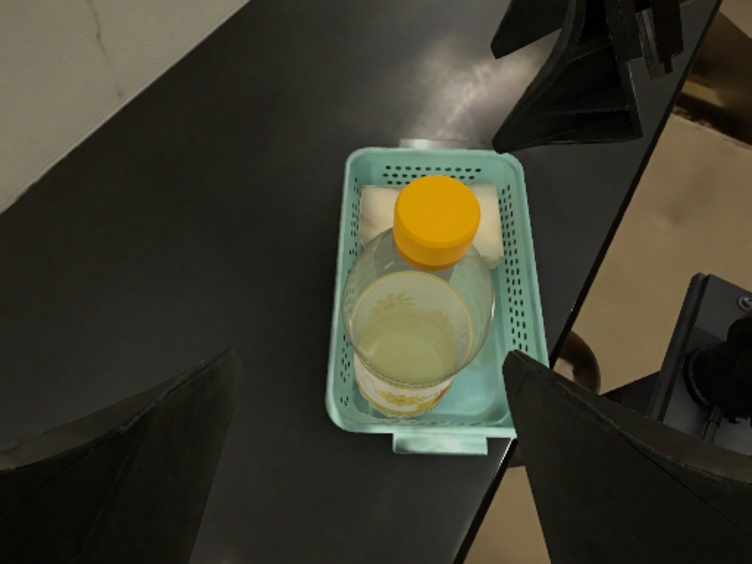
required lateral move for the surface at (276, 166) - Left
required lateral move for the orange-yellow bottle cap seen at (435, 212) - Right
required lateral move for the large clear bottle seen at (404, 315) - Right
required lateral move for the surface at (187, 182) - Left
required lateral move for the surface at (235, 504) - Left
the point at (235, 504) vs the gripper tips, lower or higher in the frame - Lower
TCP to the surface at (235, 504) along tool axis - 2.9 cm
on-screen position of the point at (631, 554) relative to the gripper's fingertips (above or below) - Below
